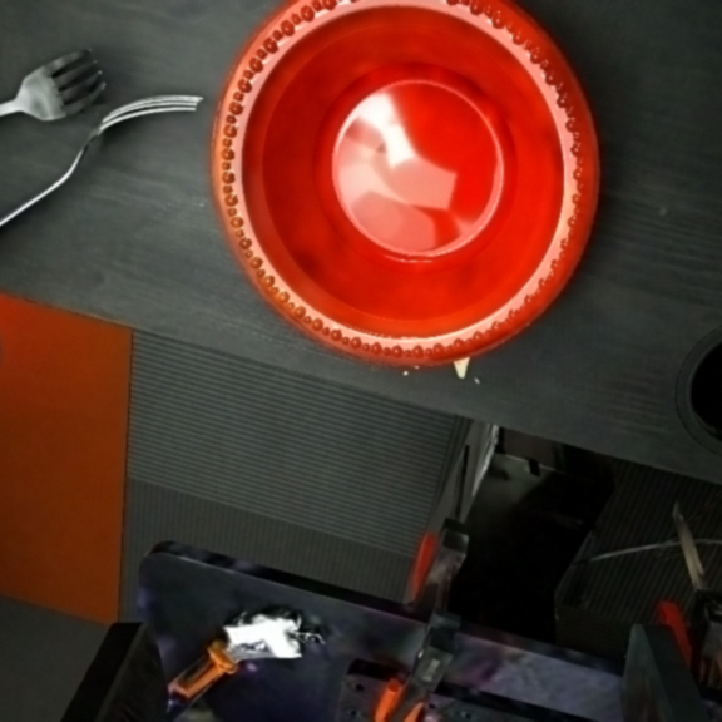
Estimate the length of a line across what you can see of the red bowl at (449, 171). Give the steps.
True span ≈ 17.8 cm
Edge pixels: (213, 183), (598, 183)
Apparent span = 598 - 213 = 385 px
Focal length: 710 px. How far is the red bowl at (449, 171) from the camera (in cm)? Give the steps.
Depth = focal length · true span / apparent span = 710 · 17.8 / 385 = 32.8 cm
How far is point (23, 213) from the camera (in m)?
0.408
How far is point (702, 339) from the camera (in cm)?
37.9
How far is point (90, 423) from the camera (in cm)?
138.5
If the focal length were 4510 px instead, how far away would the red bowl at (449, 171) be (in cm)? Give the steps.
Depth = focal length · true span / apparent span = 4510 · 17.8 / 385 = 208.5 cm
